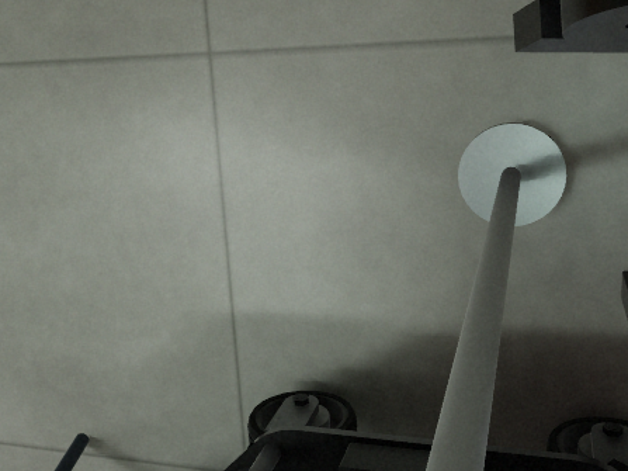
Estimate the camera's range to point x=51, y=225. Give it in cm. about 106.5 centimetres
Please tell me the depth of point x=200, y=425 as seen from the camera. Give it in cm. about 108.5 centimetres
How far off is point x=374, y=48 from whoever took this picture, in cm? about 86.7 centimetres
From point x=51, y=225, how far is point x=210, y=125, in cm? about 29.8 centimetres
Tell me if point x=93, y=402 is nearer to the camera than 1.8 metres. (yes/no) yes
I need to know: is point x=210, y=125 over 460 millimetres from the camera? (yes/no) yes
